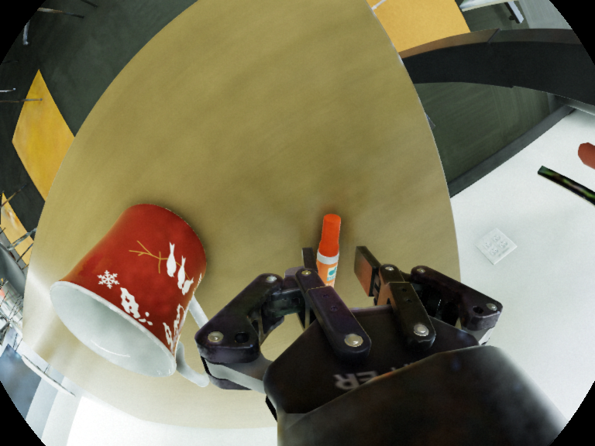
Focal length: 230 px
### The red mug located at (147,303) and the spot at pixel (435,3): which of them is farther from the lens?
spot at pixel (435,3)

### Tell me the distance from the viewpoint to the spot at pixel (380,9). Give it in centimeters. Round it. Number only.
58

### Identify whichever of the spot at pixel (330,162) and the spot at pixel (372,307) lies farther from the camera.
spot at pixel (330,162)

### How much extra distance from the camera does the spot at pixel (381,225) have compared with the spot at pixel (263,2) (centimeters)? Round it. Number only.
8

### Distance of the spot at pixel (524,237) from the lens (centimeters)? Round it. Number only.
52

